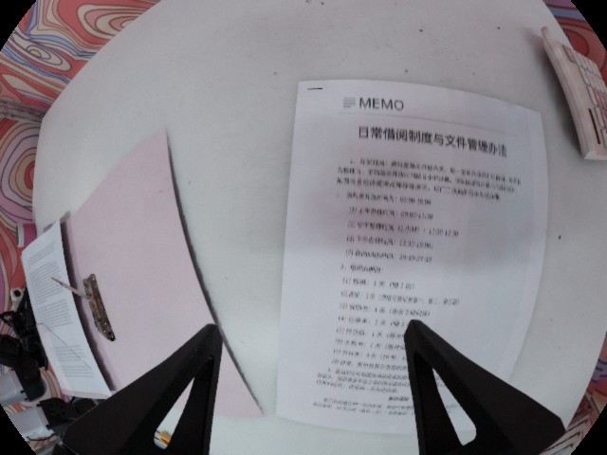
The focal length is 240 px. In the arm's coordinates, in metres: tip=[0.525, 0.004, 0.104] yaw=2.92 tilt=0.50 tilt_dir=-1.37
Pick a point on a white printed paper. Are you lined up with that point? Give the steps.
White printed paper: at (384, 205)
Going straight down, the gripper lands at: (333, 287)
Error right in the image ≈ 0.035 m
Error up in the image ≈ 0.057 m
Image right, in the arm's axes = (cos(yaw), sin(yaw)) = (cos(2.92), sin(2.92)) = (-0.976, 0.220)
Image up, in the arm's axes = (-sin(yaw), cos(yaw)) = (-0.220, -0.976)
Move = error right × image right + error up × image up = 0.035 × (-0.976, 0.220) + 0.057 × (-0.220, -0.976) = (-0.047, -0.048) m
Target = tip + move = (0.525, 0.004) + (-0.047, -0.048) = (0.478, -0.044) m
Distance to move = √((-0.047)² + (-0.048)²) = 0.067 m
Lined up (within 0.02 m)? 0.067 ≥ 0.02, so no
